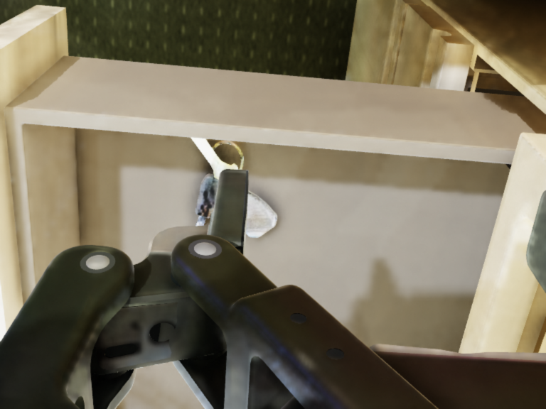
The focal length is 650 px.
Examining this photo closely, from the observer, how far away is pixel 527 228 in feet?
0.935

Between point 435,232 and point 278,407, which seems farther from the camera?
point 435,232

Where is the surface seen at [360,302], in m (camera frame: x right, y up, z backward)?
(0.064, -0.072, -0.476)

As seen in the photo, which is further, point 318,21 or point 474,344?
point 318,21

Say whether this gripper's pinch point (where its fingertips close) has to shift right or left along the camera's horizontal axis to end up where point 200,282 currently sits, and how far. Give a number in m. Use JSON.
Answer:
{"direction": "left", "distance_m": 0.043}

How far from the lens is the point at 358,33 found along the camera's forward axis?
797 millimetres

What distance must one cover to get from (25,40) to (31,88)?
26 millimetres

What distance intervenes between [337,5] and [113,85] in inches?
24.88

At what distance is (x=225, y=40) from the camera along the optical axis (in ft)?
3.094

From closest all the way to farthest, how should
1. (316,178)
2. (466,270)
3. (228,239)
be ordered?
(228,239) → (316,178) → (466,270)

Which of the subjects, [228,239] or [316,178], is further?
[316,178]

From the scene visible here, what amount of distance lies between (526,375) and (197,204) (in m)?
0.345

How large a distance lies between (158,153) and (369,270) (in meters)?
0.169

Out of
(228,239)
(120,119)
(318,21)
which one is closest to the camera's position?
(228,239)

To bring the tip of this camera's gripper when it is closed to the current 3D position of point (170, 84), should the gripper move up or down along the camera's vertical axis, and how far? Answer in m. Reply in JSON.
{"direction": "up", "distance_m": 0.066}

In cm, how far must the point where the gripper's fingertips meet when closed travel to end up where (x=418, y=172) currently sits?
26.5

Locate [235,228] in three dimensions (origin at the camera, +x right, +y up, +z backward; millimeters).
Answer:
(-8, -5, -131)

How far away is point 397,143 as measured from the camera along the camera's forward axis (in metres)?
0.323

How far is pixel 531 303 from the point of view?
303 mm

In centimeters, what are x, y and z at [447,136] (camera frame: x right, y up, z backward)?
(8.9, 3.5, -33.3)

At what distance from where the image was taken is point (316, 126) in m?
0.328

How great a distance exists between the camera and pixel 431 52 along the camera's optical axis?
46.0cm

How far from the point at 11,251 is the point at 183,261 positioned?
261mm

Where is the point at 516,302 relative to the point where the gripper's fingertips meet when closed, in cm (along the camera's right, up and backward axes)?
(8.3, -4.8, -12.9)

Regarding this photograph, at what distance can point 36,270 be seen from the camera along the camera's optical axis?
35.9 cm

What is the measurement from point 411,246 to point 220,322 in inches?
14.41

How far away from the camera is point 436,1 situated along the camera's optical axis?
1.769 feet
